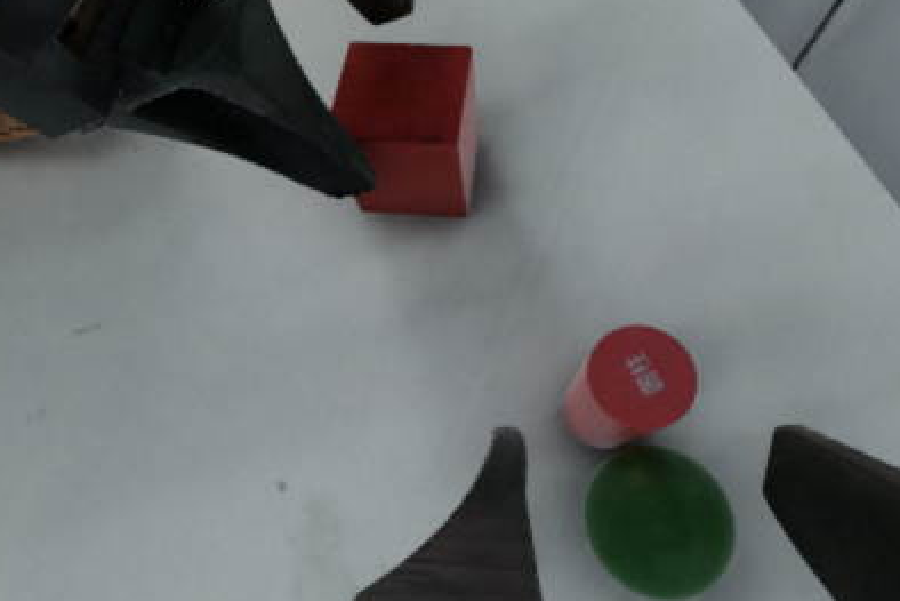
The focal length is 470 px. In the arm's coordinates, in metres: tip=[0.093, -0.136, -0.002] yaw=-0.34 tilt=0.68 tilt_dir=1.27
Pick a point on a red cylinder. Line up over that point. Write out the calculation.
Red cylinder: pixel (640, 371)
Spot straight below the gripper: (622, 463)
Gap right in the image ~ 0.001 m
Gap up in the image ~ 0.022 m
Image right, in the arm's axes = (cos(yaw), sin(yaw)) = (cos(-0.34), sin(-0.34)) = (0.943, -0.333)
Image up, in the arm's axes = (-sin(yaw), cos(yaw)) = (0.333, 0.943)
Move = gap right * image right + gap up * image up = 0.001 * (0.943, -0.333) + 0.022 * (0.333, 0.943) = (0.008, 0.020) m
Goal = tip + move = (0.093, -0.136) + (0.008, 0.020) = (0.101, -0.116) m
Length of the move = sqrt(0.008**2 + 0.020**2) = 0.022 m
Lined up before the move (within 0.02 m)? 0.022 >= 0.02, so no
